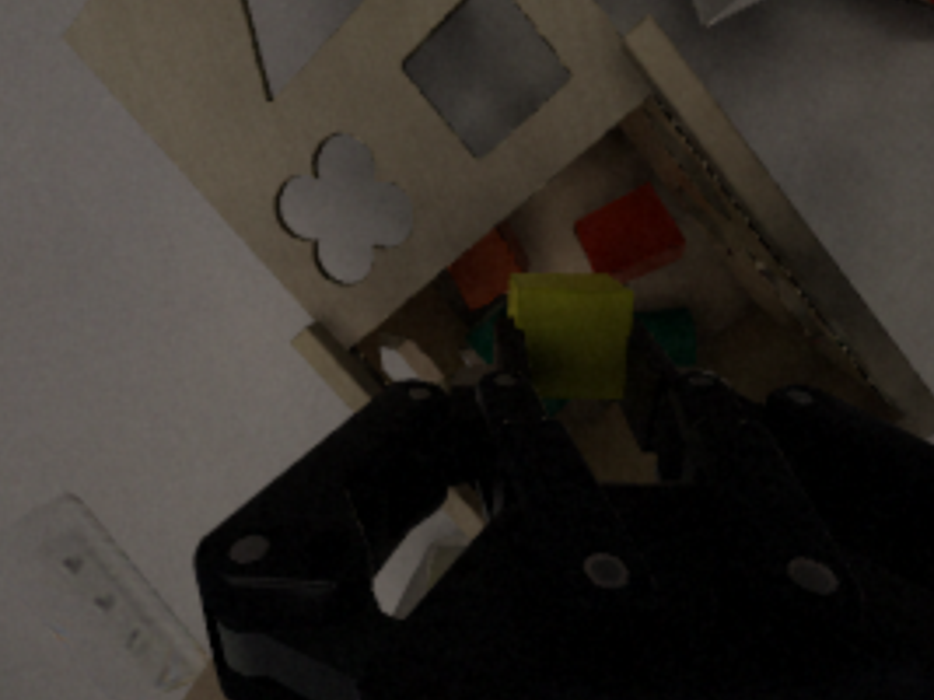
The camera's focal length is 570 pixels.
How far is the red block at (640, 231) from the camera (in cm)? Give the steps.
Actual size ≈ 3.9 cm
Endpoints: (587, 258), (671, 217)
Size in the image = sqrt((671 - 587)^2 + (258 - 217)^2) = 93 px
Distance from the camera = focal length * actual size / size in the image = 570 * 3.9 / 93 = 23.9 cm
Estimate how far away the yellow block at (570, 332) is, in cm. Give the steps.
Actual size ≈ 3.5 cm
Endpoints: (570, 273), (570, 399)
Size in the image = 399 - 273 = 126 px
Distance from the camera = focal length * actual size / size in the image = 570 * 3.5 / 126 = 15.8 cm
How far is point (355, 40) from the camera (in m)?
0.165
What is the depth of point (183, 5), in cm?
17.1
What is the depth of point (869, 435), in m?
0.105
